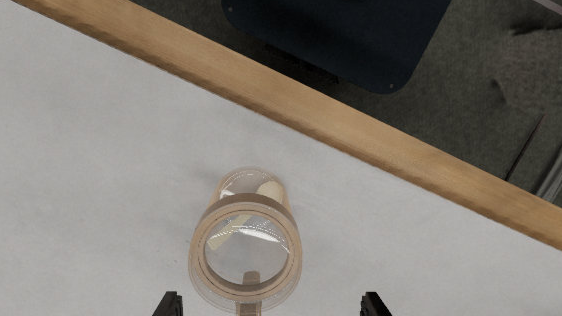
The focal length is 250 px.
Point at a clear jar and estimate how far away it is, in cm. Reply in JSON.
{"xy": [236, 246], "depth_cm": 15.3}
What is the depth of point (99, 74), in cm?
24.6
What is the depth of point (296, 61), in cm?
76.2
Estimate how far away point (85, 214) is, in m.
0.27
